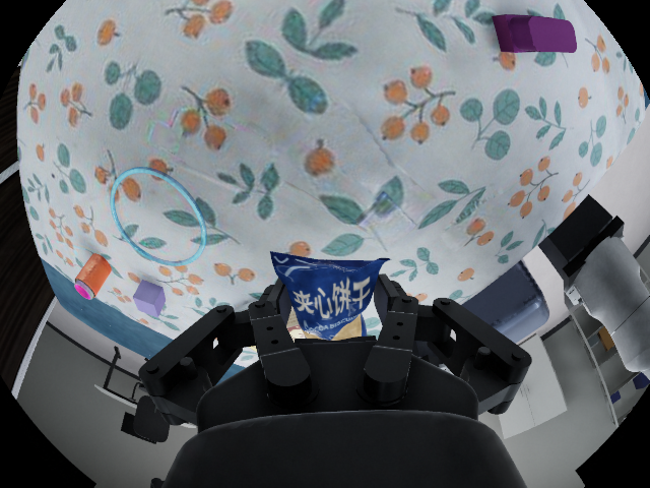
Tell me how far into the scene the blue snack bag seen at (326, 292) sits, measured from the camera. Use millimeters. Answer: ~141 millimetres
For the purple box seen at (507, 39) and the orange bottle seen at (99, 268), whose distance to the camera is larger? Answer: the orange bottle
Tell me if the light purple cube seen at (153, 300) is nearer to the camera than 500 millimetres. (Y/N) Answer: Y
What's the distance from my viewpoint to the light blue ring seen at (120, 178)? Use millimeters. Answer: ~181 millimetres
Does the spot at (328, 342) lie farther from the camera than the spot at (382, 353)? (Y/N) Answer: Y
